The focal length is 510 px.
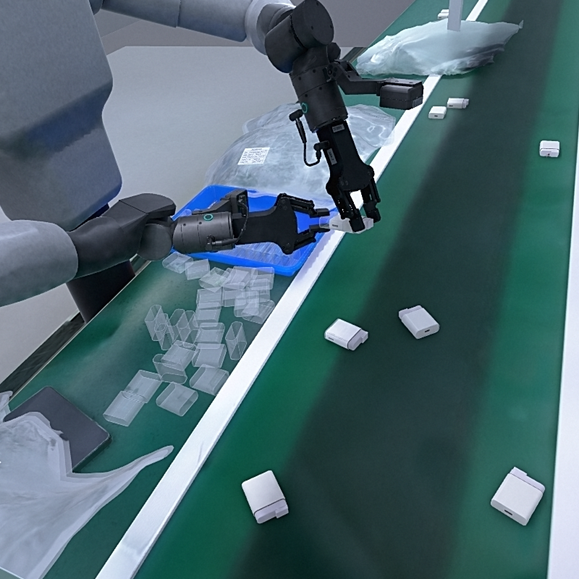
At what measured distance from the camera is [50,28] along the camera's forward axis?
2.356 feet

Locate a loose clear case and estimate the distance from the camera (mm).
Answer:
(147,384), 733 mm

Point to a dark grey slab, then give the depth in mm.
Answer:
(53, 405), 727 mm

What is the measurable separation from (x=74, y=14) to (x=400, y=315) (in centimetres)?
65.3

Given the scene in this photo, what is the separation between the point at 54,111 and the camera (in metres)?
0.747

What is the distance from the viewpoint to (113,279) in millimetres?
971

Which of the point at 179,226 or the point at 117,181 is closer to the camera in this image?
the point at 179,226

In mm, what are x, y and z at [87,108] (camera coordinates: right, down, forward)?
(-316, -281, 808)

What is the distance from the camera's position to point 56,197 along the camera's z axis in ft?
2.641

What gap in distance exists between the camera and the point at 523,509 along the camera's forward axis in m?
0.539

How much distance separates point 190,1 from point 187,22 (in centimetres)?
3.4

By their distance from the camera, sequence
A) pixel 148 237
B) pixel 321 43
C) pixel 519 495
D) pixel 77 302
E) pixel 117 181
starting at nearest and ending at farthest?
pixel 519 495 → pixel 321 43 → pixel 148 237 → pixel 117 181 → pixel 77 302

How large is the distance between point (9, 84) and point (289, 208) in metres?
0.403

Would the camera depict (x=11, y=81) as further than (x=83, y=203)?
No

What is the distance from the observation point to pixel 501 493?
555 millimetres

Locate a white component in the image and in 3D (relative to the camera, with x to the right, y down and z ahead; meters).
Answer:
[522, 501], at (0.256, 0.233, 0.546)

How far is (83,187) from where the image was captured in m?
0.844

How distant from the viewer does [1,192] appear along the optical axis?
82.6 cm

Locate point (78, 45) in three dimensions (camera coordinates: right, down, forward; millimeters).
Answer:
(-311, -357, 765)

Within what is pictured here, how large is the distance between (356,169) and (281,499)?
0.449m
